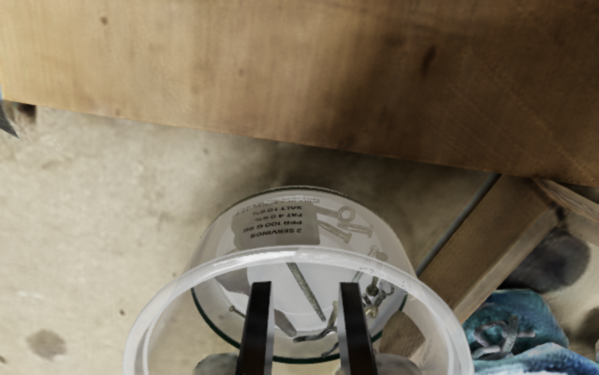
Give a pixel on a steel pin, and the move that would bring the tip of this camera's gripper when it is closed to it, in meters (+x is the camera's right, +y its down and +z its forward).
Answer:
(314, 303), offset (0.005, 0.016, 0.063)

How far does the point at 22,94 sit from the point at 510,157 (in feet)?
0.56

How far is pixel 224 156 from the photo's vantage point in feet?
0.59

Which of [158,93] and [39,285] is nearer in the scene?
[158,93]

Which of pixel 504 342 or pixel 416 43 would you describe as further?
pixel 504 342

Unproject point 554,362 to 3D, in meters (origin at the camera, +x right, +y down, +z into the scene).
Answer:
(0.107, 0.073, 0.185)

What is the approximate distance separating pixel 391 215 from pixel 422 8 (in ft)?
0.29

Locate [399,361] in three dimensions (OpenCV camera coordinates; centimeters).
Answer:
(2.6, 4.6, 11.6)

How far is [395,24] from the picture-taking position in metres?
0.14

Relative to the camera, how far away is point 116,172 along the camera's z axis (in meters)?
0.18

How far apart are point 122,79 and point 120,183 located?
0.185 ft

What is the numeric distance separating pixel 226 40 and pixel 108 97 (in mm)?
45

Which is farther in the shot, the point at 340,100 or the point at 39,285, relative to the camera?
the point at 39,285

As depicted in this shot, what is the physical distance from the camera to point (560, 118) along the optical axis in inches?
5.90

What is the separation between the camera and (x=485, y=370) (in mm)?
186

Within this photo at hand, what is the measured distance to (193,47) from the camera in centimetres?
14.0

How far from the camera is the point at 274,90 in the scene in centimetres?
14.6

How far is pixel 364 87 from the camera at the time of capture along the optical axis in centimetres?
14.5
